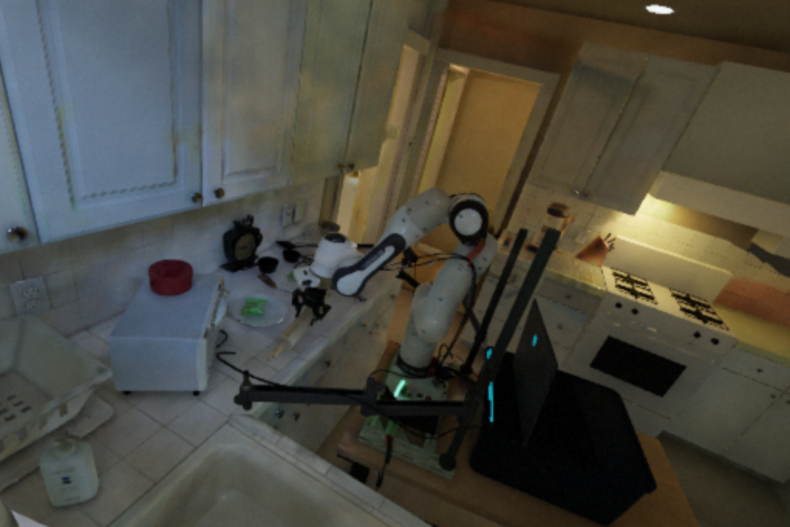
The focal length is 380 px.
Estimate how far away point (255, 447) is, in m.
0.973
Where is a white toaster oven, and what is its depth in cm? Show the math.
Position in the image: (170, 360)
Opposite edges: (110, 334), (219, 334)
Size in the image = 219 - 110 = 109 px
True size ≈ 31.0 cm
Distance from the camera = focal length * true size / size in the image = 380 * 31.0 / 109 = 108.1 cm
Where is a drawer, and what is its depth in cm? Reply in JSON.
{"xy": [554, 292], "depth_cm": 264.1}
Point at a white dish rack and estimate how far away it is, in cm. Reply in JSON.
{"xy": [36, 363], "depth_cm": 97.2}
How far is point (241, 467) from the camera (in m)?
0.986
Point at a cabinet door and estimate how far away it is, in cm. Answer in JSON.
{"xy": [238, 62], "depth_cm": 96.0}
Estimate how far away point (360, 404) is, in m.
0.705
